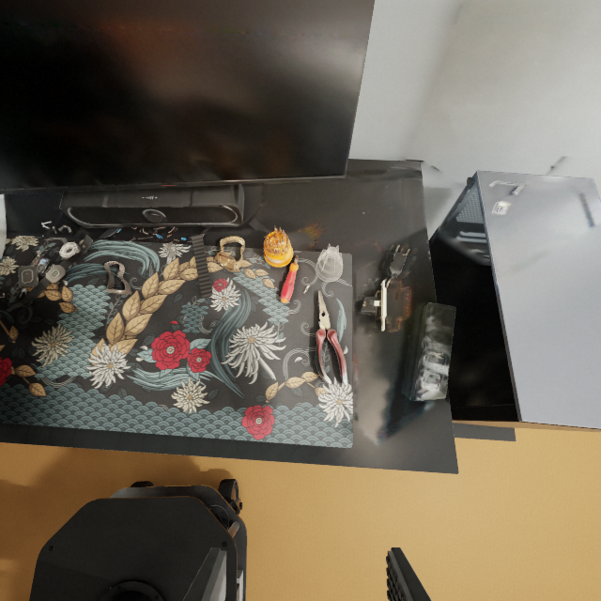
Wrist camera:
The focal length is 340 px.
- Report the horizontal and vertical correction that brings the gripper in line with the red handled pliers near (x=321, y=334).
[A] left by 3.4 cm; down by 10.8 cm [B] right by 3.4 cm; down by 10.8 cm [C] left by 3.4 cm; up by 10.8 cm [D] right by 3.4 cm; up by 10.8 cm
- D
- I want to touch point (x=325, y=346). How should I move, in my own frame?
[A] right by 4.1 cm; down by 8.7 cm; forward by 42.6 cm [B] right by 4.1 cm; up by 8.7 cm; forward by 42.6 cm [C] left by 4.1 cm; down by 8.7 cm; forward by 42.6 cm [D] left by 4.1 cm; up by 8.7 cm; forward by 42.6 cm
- B
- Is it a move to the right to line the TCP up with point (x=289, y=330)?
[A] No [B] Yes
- A
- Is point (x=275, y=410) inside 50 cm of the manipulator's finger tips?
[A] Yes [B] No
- A
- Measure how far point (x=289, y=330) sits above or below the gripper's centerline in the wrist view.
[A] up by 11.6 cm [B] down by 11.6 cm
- A
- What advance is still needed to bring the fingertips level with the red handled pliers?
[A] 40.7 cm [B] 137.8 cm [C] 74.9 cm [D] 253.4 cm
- A
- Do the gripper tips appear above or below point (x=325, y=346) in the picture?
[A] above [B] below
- B
